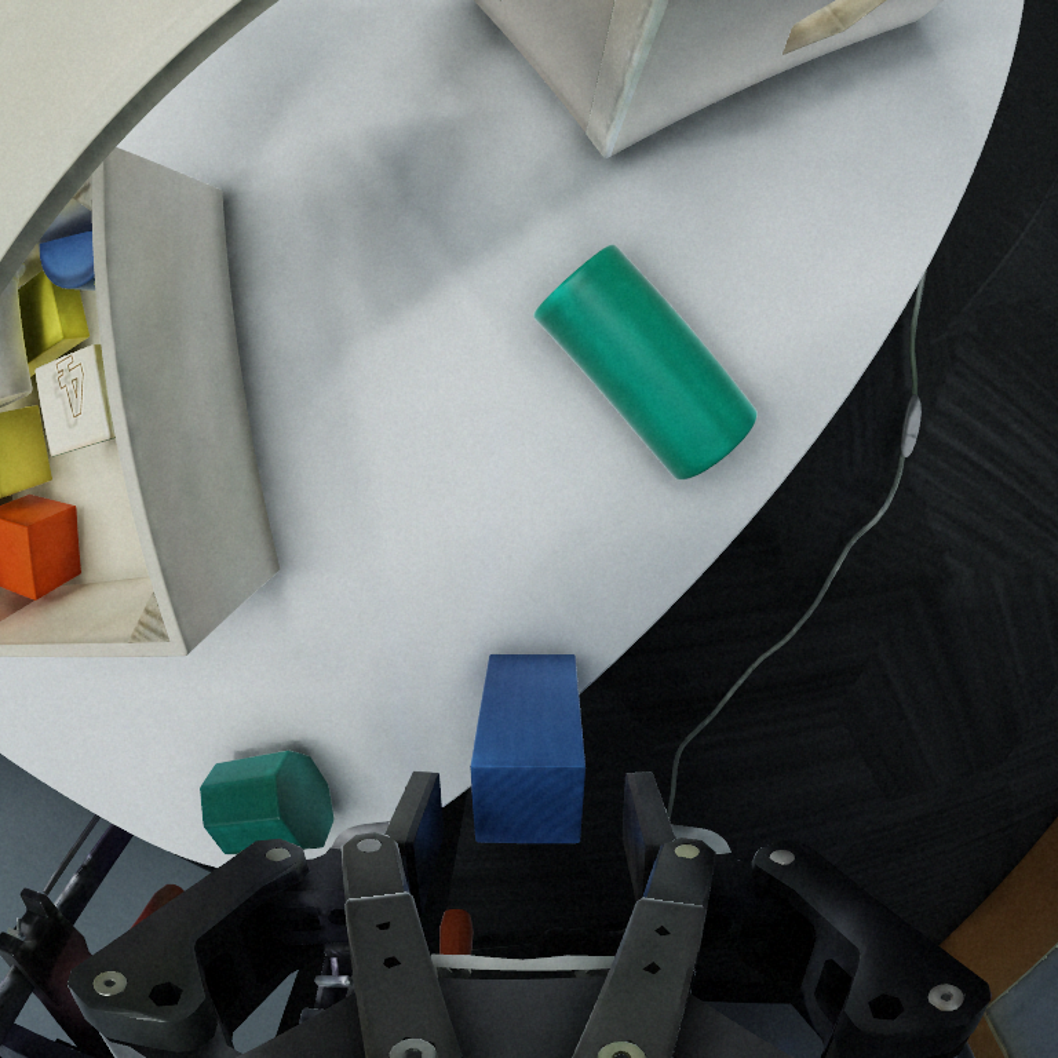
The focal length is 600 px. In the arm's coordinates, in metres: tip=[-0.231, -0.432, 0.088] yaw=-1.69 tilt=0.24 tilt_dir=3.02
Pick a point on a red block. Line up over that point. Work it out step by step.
Red block: at (33, 526)
Going straight down, the gripper lands at: (535, 696)
Offset right in the image ≈ -0.177 m
Offset up in the image ≈ 0.071 m
Image right, in the arm's axes = (cos(yaw), sin(yaw)) = (cos(-1.69), sin(-1.69)) = (-0.119, -0.993)
Image up, in the arm's axes = (-sin(yaw), cos(yaw)) = (0.993, -0.119)
Move = offset right · image right + offset up · image up = -0.177 · (-0.119, -0.993) + 0.071 · (0.993, -0.119) = (0.092, 0.167) m
Goal = tip + move = (-0.231, -0.432) + (0.092, 0.167) = (-0.139, -0.265) m
Distance to move = √(0.092² + 0.167²) = 0.191 m
Lined up to begin with (within 0.02 m)? 0.191 ≥ 0.02, so no
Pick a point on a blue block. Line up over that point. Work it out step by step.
Blue block: at (529, 704)
Going straight down, the gripper lands at: (535, 696)
Offset right in the image ≈ -0.001 m
Offset up in the image ≈ 0.018 m
Image right, in the arm's axes = (cos(yaw), sin(yaw)) = (cos(-1.69), sin(-1.69)) = (-0.119, -0.993)
Image up, in the arm's axes = (-sin(yaw), cos(yaw)) = (0.993, -0.119)
Move = offset right · image right + offset up · image up = -0.001 · (-0.119, -0.993) + 0.018 · (0.993, -0.119) = (0.018, -0.001) m
Goal = tip + move = (-0.231, -0.432) + (0.018, -0.001) = (-0.213, -0.433) m
Distance to move = √(0.018² + (-0.001)²) = 0.018 m
Lined up to begin with (within 0.02 m)? 0.018 < 0.02, so yes
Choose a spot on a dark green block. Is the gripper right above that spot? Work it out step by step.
Dark green block: at (269, 798)
Going straight down, the gripper lands at: (535, 696)
Offset right in the image ≈ -0.095 m
Offset up in the image ≈ -0.030 m
Image right, in the arm's axes = (cos(yaw), sin(yaw)) = (cos(-1.69), sin(-1.69)) = (-0.119, -0.993)
Image up, in the arm's axes = (-sin(yaw), cos(yaw)) = (0.993, -0.119)
Move = offset right · image right + offset up · image up = -0.095 · (-0.119, -0.993) + (-0.030) · (0.993, -0.119) = (-0.018, 0.098) m
Goal = tip + move = (-0.231, -0.432) + (-0.018, 0.098) = (-0.249, -0.334) m
Distance to move = √((-0.018)² + 0.098²) = 0.100 m
Lined up (within 0.02 m)? 0.100 ≥ 0.02, so no
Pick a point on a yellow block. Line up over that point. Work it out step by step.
Yellow block: at (18, 447)
Going straight down, the gripper lands at: (535, 696)
Offset right in the image ≈ -0.190 m
Offset up in the image ≈ 0.099 m
Image right, in the arm's axes = (cos(yaw), sin(yaw)) = (cos(-1.69), sin(-1.69)) = (-0.119, -0.993)
Image up, in the arm's axes = (-sin(yaw), cos(yaw)) = (0.993, -0.119)
Move = offset right · image right + offset up · image up = -0.190 · (-0.119, -0.993) + 0.099 · (0.993, -0.119) = (0.121, 0.177) m
Goal = tip + move = (-0.231, -0.432) + (0.121, 0.177) = (-0.110, -0.255) m
Distance to move = √(0.121² + 0.177²) = 0.214 m
Lined up to begin with (within 0.02 m)? 0.214 ≥ 0.02, so no
